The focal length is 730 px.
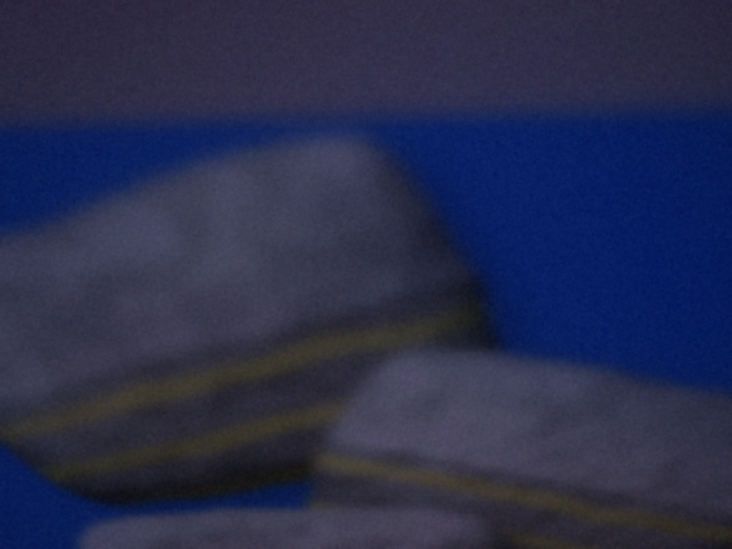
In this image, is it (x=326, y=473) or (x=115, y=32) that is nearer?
(x=115, y=32)

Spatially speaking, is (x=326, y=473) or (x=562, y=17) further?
(x=326, y=473)

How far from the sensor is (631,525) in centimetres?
6.0

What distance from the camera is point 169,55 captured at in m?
0.035

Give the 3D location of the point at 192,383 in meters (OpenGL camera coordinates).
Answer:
(-0.012, -0.008, -0.051)

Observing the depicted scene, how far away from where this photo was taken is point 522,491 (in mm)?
58

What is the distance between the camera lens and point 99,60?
0.116 ft

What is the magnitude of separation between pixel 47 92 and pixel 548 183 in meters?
0.026

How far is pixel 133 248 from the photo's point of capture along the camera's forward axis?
0.043 m

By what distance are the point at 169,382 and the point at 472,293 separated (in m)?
0.022

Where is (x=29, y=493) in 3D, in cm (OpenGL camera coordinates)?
(-2.8, -1.8, -6.1)

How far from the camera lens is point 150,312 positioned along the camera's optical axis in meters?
0.046

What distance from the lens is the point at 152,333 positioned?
0.048 m

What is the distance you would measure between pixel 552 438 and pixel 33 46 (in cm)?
4.1

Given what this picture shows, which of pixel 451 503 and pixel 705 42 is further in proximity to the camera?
pixel 451 503

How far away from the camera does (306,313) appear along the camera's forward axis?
0.046 meters

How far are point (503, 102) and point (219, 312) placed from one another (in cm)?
2.2

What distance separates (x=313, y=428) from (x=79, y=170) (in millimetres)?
25

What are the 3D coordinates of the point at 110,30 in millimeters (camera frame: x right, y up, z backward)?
(-12, 11, -34)

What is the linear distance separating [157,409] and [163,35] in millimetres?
28

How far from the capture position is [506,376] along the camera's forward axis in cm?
4.9
